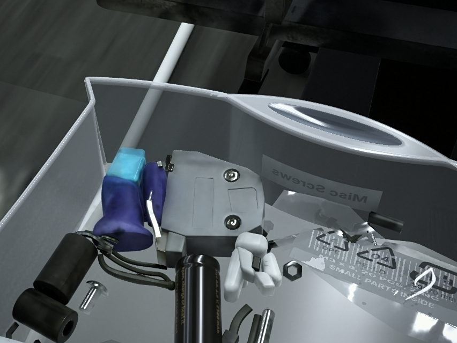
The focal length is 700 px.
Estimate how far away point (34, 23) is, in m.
1.830
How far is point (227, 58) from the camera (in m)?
1.707
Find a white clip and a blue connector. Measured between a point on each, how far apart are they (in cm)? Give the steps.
White clip: at (256, 250), depth: about 21.4 cm
Blue connector: at (119, 198), depth: about 23.3 cm
Difference in the image plane: about 4.6 cm
Depth difference = 23.3 - 21.4 = 1.9 cm
Distance = sqrt(difference in the image plane^2 + depth difference^2) = sqrt(4.6^2 + 1.9^2) = 5.0 cm
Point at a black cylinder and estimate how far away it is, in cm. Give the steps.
Pixel: (63, 271)
Opposite edges: (50, 257), (83, 277)
Span in pixels = sqrt((83 - 50)^2 + (277 - 257)^2) = 39 px
Physical span: about 1.2 cm
Depth = focal length * physical span / span in pixels = 700 * 1.2 / 39 = 21.5 cm
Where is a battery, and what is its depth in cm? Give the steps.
Pixel: (205, 332)
Opposite edges: (174, 302), (220, 302)
Span in pixels = 220 - 174 = 46 px
Physical span: about 1.4 cm
Depth = focal length * physical span / span in pixels = 700 * 1.4 / 46 = 21.3 cm
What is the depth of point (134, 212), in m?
0.230
